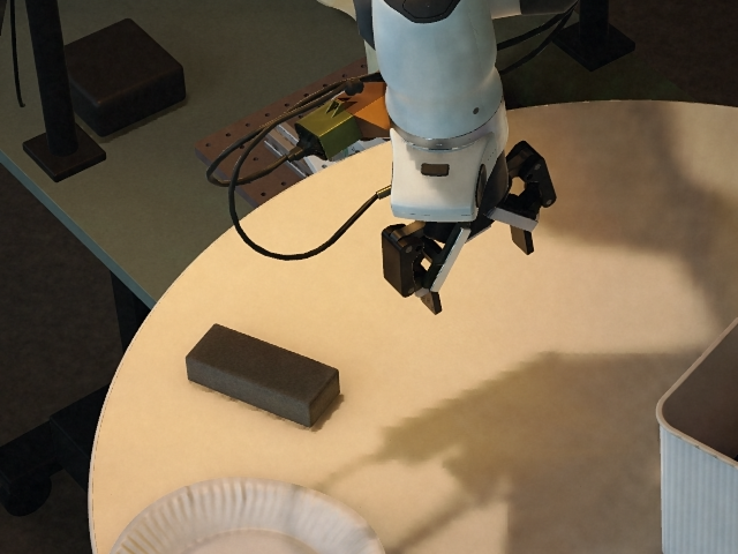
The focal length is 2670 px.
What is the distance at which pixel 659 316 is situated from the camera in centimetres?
231.9

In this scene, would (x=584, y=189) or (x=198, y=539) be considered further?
(x=584, y=189)

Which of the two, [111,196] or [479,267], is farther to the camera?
[111,196]

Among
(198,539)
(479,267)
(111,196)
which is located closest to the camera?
(198,539)

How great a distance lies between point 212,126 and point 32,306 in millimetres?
1185

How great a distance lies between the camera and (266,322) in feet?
7.657

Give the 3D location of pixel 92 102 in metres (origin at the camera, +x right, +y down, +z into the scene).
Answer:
(-0.291, -0.184, 2.816)

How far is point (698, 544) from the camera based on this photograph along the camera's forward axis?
6.802ft

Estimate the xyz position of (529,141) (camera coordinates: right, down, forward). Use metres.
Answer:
(0.150, -0.127, 2.499)

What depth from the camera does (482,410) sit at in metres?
2.245

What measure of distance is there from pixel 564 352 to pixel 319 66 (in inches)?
28.85

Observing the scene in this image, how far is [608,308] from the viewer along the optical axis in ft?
7.642

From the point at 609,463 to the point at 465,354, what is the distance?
17.5 cm

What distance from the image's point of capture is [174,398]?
227.0cm

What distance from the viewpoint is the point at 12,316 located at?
3.964 metres

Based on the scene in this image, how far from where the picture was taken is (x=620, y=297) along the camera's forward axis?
2.339m

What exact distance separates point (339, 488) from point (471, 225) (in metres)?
0.254
